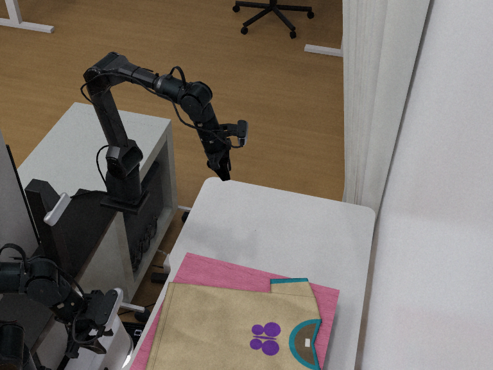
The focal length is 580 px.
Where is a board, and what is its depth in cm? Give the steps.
Pixel: (198, 270)
Edges: (179, 267), (283, 278)
Size in the image = sqrt((283 - 179)**2 + (278 - 267)**2) = 105 px
Real size ~ 29.7 cm
Distance = focal length * real size / size in the image = 580 * 29.7 / 105 = 164.1 cm
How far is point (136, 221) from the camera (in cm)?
241.6
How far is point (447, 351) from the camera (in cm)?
56.0
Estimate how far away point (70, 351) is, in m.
1.10
